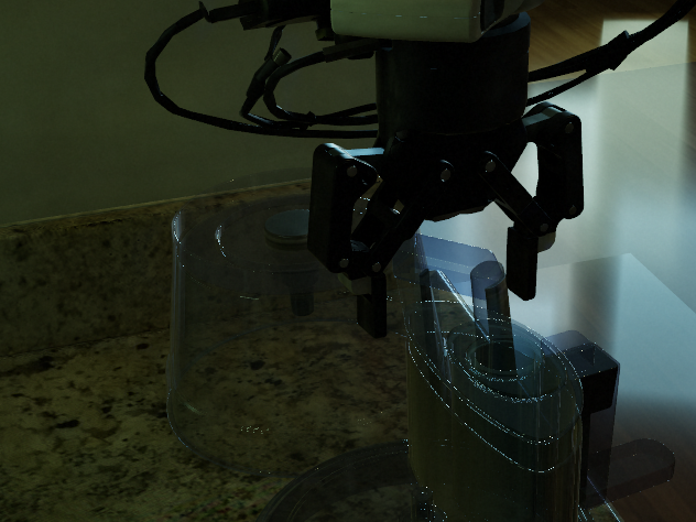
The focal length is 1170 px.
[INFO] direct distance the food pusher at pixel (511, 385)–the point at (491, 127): 5.3 inches
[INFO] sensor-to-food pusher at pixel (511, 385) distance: 23.4 inches
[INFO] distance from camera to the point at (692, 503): 82.7 inches
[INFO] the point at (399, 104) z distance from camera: 21.8 inches
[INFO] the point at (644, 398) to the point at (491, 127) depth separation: 72.8 inches
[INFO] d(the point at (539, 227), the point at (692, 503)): 64.4 inches
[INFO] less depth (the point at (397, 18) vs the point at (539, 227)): The point at (397, 18)
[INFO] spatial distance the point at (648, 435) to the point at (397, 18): 76.7 inches
